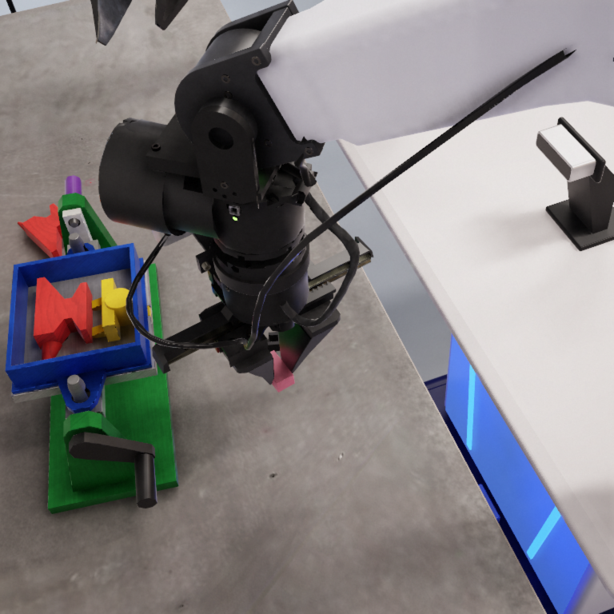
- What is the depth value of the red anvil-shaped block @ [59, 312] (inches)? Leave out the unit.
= 24.1
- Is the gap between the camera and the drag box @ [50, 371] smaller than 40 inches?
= yes
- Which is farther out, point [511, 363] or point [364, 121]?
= point [511, 363]
